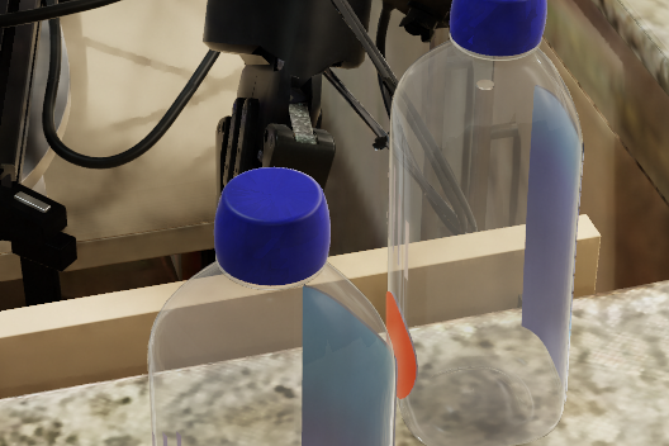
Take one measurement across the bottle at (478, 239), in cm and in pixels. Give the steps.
Real size ≈ 6.6 cm
Endpoints: (387, 237), (576, 242)
Size in the image = √((576 - 387)² + (242 - 237)²) = 189 px
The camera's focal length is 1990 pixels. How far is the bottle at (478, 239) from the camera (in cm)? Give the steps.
Distance from the camera = focal length × real size / size in the image = 1990 × 6.6 / 189 = 69.5 cm
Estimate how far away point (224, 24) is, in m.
0.893
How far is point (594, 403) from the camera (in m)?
0.746
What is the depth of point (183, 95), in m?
1.003
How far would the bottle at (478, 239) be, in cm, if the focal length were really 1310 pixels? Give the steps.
Distance from the camera = focal length × real size / size in the image = 1310 × 6.6 / 189 = 45.7 cm
